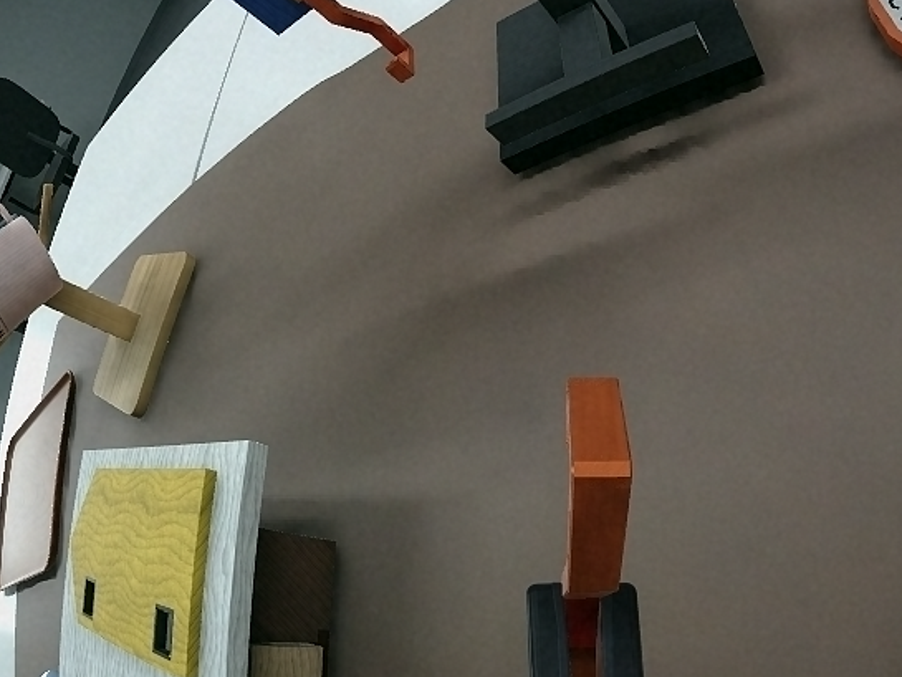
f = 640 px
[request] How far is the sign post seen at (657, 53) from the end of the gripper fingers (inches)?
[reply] Something like 9.1 inches.
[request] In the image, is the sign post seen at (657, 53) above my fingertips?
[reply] Yes.
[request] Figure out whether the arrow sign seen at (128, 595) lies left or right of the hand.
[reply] From what I can see, left.
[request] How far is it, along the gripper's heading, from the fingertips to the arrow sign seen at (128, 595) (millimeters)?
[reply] The arrow sign seen at (128, 595): 103 millimeters.
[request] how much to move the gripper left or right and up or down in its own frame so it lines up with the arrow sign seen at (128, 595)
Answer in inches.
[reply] It's 9.2 inches to the left and 6.2 inches down in the gripper's frame.
